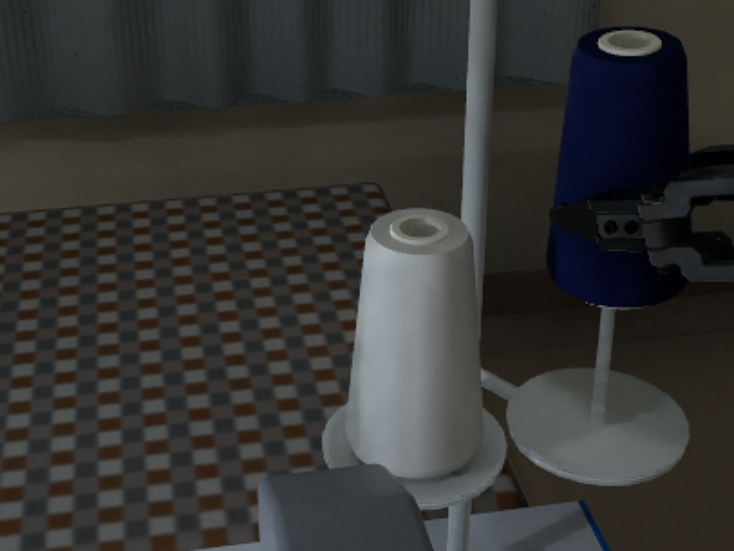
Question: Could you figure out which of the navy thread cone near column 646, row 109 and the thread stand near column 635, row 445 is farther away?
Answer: the thread stand

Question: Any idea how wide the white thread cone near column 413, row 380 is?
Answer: around 5.1 centimetres

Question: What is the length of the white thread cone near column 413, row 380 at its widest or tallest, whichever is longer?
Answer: around 11.4 centimetres

